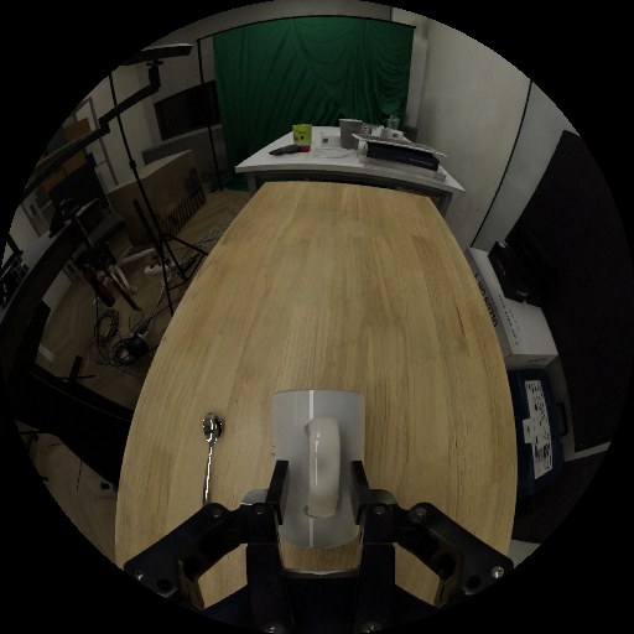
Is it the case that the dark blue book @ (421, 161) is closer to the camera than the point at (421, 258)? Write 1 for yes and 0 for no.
0
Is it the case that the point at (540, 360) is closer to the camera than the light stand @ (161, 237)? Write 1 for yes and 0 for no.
1
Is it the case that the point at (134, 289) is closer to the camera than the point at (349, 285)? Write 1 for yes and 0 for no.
0
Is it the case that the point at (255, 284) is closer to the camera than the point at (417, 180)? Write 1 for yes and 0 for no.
1
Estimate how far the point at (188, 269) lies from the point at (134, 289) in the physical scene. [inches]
17.9
